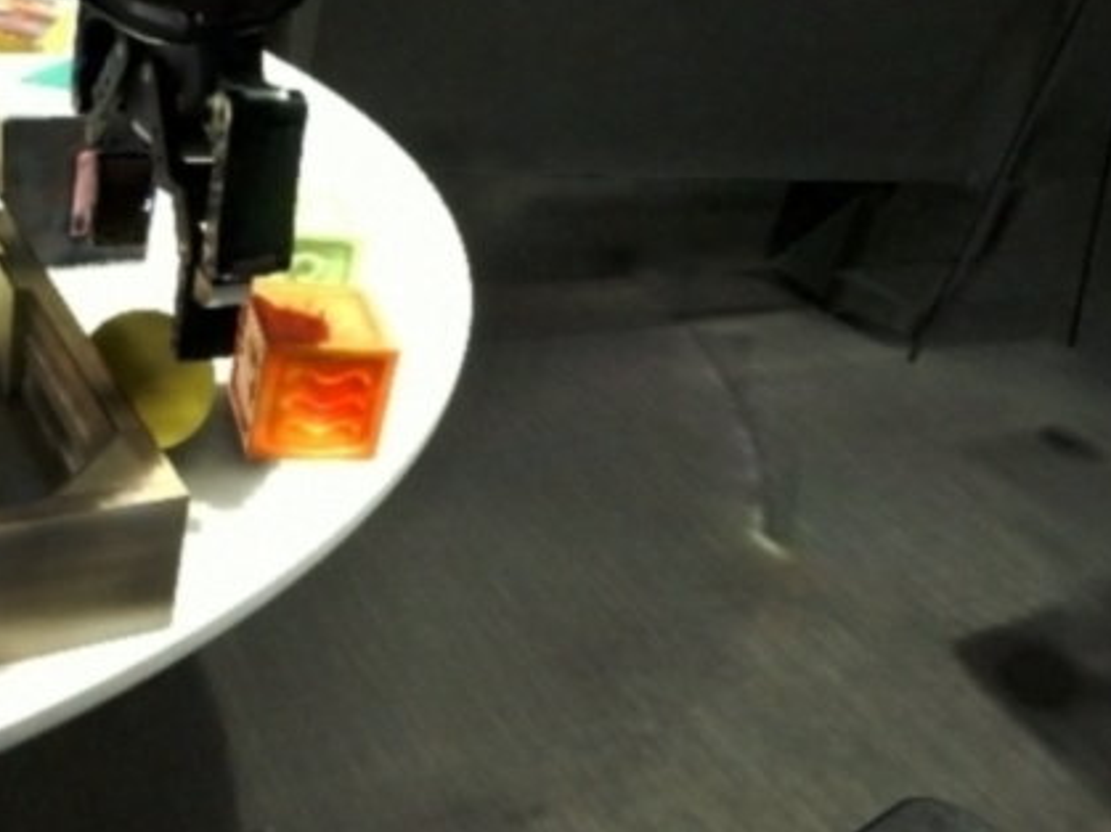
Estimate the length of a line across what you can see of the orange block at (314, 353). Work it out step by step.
Physical size ≈ 7.3 cm
Opposite edges: (311, 457), (317, 283)
Apparent size = √((317 - 311)² + (457 - 283)²) = 174 px
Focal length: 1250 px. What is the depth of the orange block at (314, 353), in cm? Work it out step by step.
Distance = focal length · physical size / apparent size = 1250 · 7.3 / 174 = 52.4 cm
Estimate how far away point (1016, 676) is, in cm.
172.3
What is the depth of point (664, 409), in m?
2.19
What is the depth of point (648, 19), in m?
2.06
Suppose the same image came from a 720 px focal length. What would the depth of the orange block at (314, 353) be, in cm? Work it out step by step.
Distance = focal length · physical size / apparent size = 720 · 7.3 / 174 = 30.2 cm
